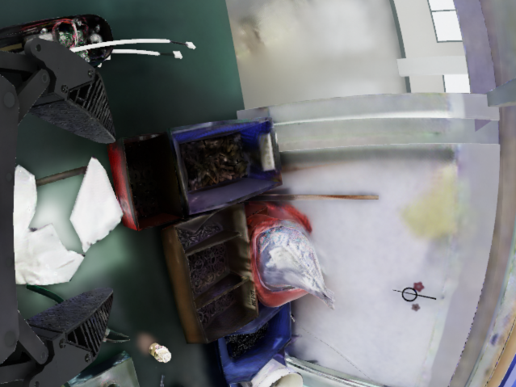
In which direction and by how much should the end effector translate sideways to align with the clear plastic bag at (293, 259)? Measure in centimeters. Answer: My estimate is 16.3 centimeters right.
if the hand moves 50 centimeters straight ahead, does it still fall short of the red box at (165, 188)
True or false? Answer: False
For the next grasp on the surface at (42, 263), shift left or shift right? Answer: I'm going with left.
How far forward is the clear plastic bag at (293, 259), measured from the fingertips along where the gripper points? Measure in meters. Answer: About 0.315 meters.
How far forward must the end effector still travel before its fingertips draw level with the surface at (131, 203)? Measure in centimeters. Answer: The surface at (131, 203) is 16.8 centimeters ahead.
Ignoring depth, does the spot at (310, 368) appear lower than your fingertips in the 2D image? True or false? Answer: True.
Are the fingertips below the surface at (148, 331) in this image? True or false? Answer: False.
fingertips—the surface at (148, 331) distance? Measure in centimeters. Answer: 32.6 centimeters in a straight line.
